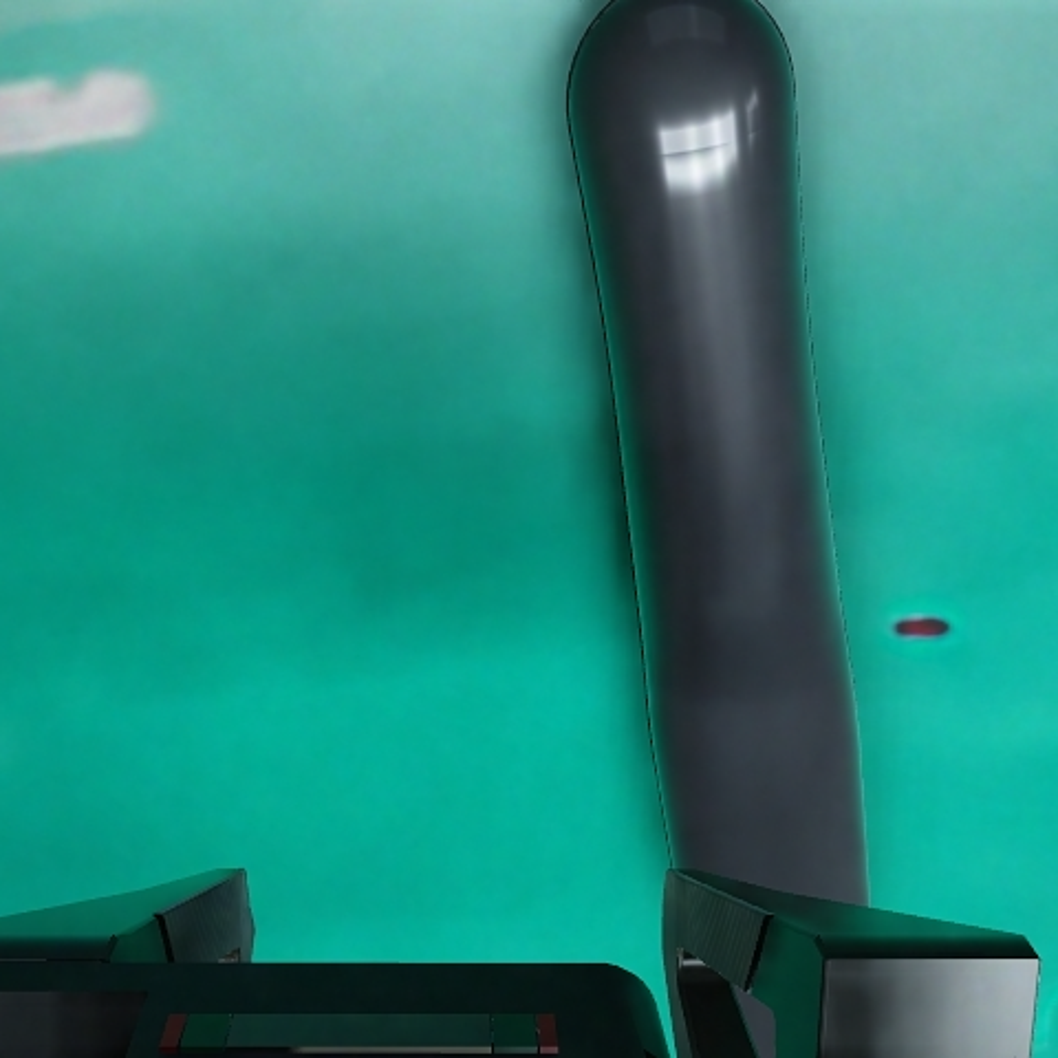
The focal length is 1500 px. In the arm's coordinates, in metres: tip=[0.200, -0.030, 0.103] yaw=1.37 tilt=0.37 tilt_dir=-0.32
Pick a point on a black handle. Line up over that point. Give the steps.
Black handle: at (684, 283)
Spot straight below the gripper: (470, 632)
Offset right in the picture ≈ 0.030 m
Offset up in the picture ≈ 0.079 m
Picture right, in the arm's axes = (cos(yaw), sin(yaw)) = (cos(1.37), sin(1.37)) = (0.199, 0.980)
Picture up, in the arm's axes = (-sin(yaw), cos(yaw)) = (-0.980, 0.199)
Move = offset right * picture right + offset up * picture up = 0.030 * (0.199, 0.980) + 0.079 * (-0.980, 0.199) = (-0.071, 0.045) m
Goal = tip + move = (0.200, -0.030) + (-0.071, 0.045) = (0.129, 0.015) m
Distance to move = sqrt((-0.071)^2 + 0.045^2) = 0.084 m
Lined up before the move (within 0.02 m)? 0.084 >= 0.02, so no
